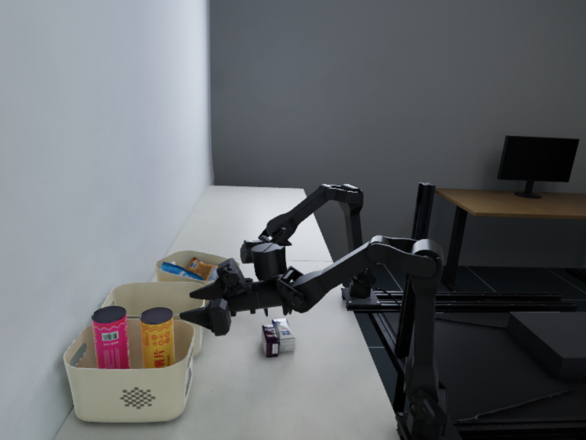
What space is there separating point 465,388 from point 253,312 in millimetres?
588

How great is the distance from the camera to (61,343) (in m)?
0.850

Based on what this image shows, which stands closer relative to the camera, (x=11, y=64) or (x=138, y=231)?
(x=11, y=64)

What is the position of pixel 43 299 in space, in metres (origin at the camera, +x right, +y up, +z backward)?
(-0.484, -0.153, -0.782)

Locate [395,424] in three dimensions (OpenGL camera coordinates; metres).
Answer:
(0.224, -0.445, -0.882)

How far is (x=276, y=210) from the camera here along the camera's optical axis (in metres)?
2.457

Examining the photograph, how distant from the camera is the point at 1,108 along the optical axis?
64.9 cm

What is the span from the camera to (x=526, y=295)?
1474 millimetres

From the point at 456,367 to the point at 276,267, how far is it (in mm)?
625

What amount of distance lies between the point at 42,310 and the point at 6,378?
0.140 m

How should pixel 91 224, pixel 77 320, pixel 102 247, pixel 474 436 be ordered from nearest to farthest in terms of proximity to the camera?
pixel 474 436, pixel 77 320, pixel 91 224, pixel 102 247

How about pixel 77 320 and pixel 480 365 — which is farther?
pixel 480 365

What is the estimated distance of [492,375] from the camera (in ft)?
3.487

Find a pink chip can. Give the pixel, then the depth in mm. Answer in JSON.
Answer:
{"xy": [102, 321], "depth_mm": 823}

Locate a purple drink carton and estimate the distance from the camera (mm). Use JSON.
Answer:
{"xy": [273, 348], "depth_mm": 1073}

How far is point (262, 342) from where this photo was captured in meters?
1.145

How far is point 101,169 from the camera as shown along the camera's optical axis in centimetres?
105.4

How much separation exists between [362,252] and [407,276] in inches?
15.16

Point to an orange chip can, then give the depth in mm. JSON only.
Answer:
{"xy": [156, 321], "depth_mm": 838}

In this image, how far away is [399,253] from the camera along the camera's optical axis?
69.7 centimetres
